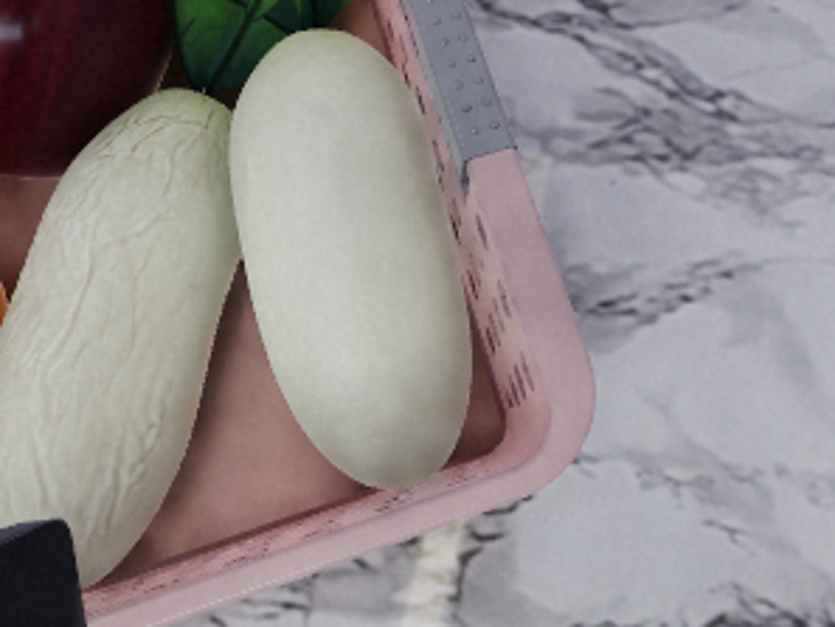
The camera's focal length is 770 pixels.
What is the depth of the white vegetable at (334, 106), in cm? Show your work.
Physical span: about 4.9 cm
Edges: (230, 130), (410, 89)
Span in pixels = sqrt((410 - 230)^2 + (130 - 89)^2) = 185 px
Depth = focal length * physical span / span in pixels = 770 * 4.9 / 185 = 20.4 cm
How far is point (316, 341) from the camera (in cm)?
18.3
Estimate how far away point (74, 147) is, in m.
0.209
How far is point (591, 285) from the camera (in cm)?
24.2
